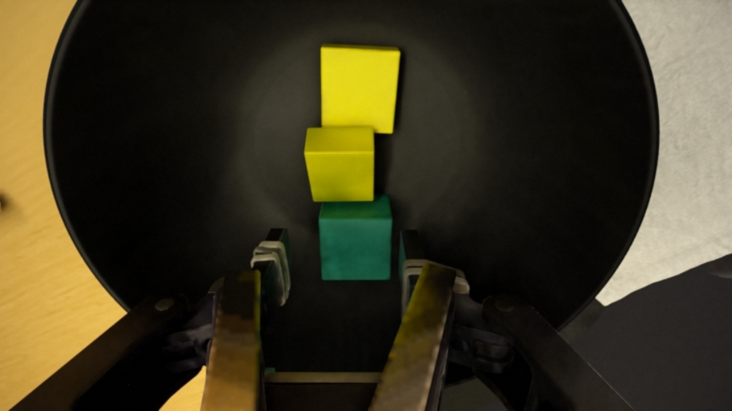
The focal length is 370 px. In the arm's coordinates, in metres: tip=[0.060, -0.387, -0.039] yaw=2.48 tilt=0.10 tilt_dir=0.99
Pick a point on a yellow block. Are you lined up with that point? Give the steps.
Yellow block: pixel (351, 82)
Where the gripper would land: (346, 215)
Error right in the picture ~ 0.004 m
Error up in the picture ~ 0.065 m
Picture right, in the arm's axes = (cos(yaw), sin(yaw)) = (cos(2.48), sin(2.48)) = (-0.789, 0.614)
Picture up, in the arm's axes = (-sin(yaw), cos(yaw)) = (-0.614, -0.789)
Move = error right * picture right + error up * picture up = 0.004 * (-0.789, 0.614) + 0.065 * (-0.614, -0.789) = (-0.043, -0.049) m
Goal = tip + move = (0.060, -0.387) + (-0.043, -0.049) = (0.017, -0.436) m
Length of the move = sqrt((-0.043)**2 + (-0.049)**2) = 0.065 m
Lined up (within 0.02 m)? 0.065 >= 0.02, so no
